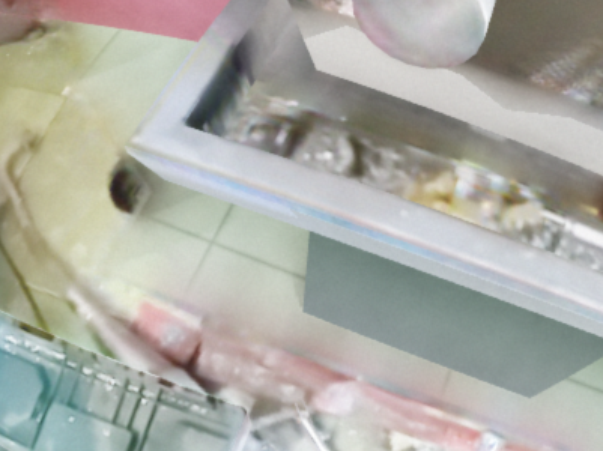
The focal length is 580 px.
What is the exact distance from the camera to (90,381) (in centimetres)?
67.5

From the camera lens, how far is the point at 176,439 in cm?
64.5

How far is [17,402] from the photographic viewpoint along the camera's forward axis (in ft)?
2.138

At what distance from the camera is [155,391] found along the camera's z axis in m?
0.673

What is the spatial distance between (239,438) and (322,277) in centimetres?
22.4

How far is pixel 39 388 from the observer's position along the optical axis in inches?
26.11

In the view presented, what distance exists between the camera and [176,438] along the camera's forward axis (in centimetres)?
64.6

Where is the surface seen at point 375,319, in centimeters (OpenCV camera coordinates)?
(9.7, 12.3, 74.9)

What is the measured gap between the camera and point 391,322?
736 mm

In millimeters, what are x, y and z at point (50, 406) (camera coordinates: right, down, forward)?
(-314, 224, 654)

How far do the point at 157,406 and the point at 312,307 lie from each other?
25.7cm

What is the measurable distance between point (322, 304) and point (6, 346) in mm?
429

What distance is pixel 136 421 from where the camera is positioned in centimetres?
65.4

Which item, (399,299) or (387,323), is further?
(387,323)

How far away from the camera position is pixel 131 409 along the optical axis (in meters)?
0.661

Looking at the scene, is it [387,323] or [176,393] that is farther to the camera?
[387,323]

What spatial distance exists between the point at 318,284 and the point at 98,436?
333 millimetres

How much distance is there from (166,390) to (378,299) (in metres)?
0.281

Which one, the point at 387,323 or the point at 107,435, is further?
the point at 387,323

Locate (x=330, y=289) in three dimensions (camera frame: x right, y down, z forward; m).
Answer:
(0.036, 0.080, 0.723)

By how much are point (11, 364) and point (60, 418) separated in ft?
0.334
